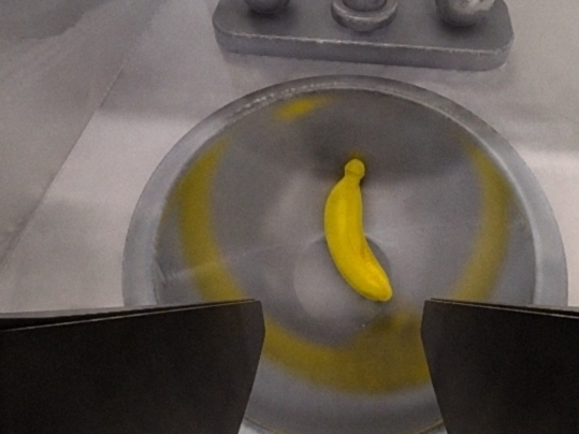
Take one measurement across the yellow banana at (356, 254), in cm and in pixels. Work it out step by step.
True span ≈ 5.9 cm
Opposite edges: (340, 181), (366, 297)
Span in pixels = sqrt((366 - 340)^2 + (297 - 181)^2) = 119 px
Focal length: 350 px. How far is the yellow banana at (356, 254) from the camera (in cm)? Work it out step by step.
Distance from the camera = focal length * true span / span in pixels = 350 * 5.9 / 119 = 17.4 cm
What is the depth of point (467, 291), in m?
0.155
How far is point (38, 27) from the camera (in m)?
0.129
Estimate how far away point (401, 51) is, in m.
0.171
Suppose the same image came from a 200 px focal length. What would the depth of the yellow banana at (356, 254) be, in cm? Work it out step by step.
Distance from the camera = focal length * true span / span in pixels = 200 * 5.9 / 119 = 9.9 cm
